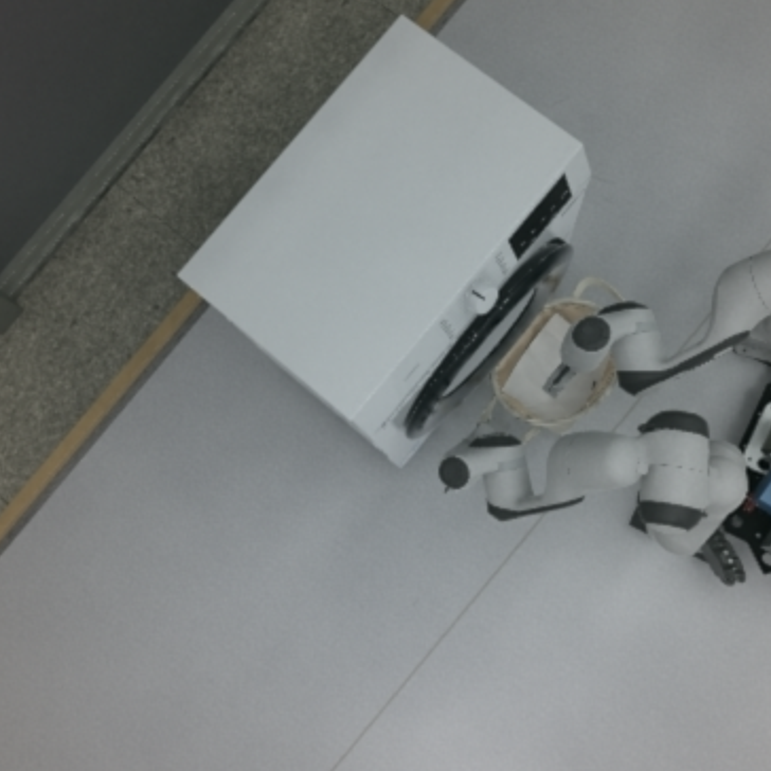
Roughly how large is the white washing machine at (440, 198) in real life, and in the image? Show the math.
Actual size ≈ 61.5 cm
Endpoints: (290, 374), (524, 102)
Apparent size = √((524 − 290)² + (374 − 102)²) = 359 px
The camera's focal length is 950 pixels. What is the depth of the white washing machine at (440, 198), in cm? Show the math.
Distance = focal length × actual size / apparent size = 950 × 61.5 / 359 = 162.7 cm
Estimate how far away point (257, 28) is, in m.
2.507
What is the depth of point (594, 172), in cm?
243.9
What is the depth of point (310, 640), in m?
2.337
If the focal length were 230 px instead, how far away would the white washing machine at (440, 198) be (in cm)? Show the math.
Distance = focal length × actual size / apparent size = 230 × 61.5 / 359 = 39.4 cm
